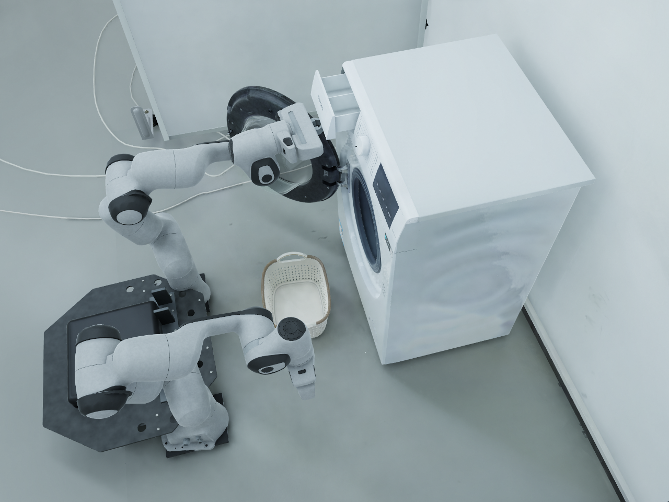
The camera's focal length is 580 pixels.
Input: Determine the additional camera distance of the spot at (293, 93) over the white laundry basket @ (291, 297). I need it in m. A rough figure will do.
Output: 0.4
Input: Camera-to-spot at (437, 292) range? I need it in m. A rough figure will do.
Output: 1.7
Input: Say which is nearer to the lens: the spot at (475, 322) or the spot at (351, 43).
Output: spot at (475, 322)
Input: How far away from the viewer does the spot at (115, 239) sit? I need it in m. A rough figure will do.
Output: 2.4
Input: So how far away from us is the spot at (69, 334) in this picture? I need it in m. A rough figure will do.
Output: 1.9
